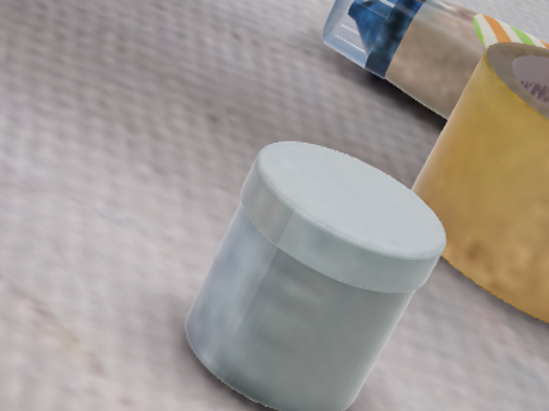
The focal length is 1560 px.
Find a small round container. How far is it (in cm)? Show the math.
Location: (329, 345)
Edge pixels: (203, 279), (373, 364)
Span in pixels = √((373 − 203)² + (364 − 279)²) = 190 px
True span ≈ 4.6 cm
Distance = focal length × true span ÷ span in pixels = 1560 × 4.6 ÷ 190 = 37.8 cm
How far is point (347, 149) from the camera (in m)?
0.547
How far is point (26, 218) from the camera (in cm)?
41.0
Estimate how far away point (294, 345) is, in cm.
36.6
